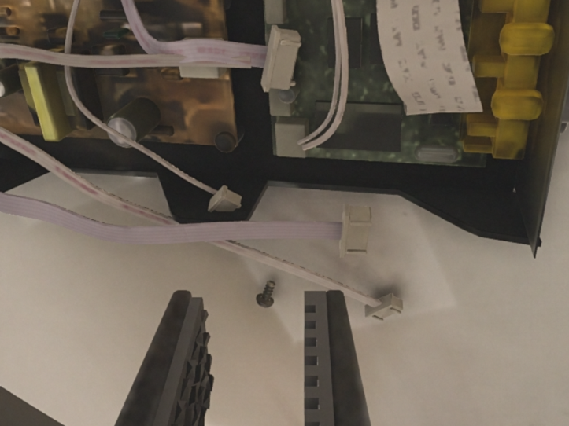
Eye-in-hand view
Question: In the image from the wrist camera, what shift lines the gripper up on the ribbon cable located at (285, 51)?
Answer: 0.5 centimeters to the right, then 4.9 centimeters up.

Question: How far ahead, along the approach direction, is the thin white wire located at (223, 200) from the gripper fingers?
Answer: ~4.0 centimeters.

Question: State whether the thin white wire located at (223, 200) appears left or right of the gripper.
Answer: Left.

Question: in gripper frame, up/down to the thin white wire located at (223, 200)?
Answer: 0.9 centimeters up.

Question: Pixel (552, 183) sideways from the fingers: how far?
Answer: 7.6 centimeters to the right.

